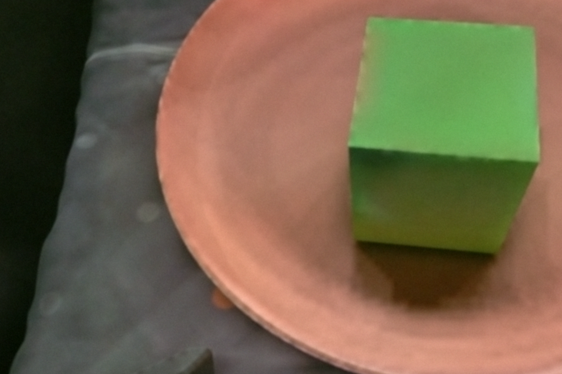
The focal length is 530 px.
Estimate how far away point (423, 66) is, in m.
0.150
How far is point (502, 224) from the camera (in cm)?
16.2
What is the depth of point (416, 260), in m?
0.180
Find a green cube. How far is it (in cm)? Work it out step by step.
Position in the image: (466, 192)
Edges: (438, 247), (451, 21)
Apparent size = sqrt((451 - 438)^2 + (247 - 21)^2) = 226 px
Real size: about 6.9 cm
Distance from the camera = focal length * real size / apparent size = 530 * 6.9 / 226 = 16.2 cm
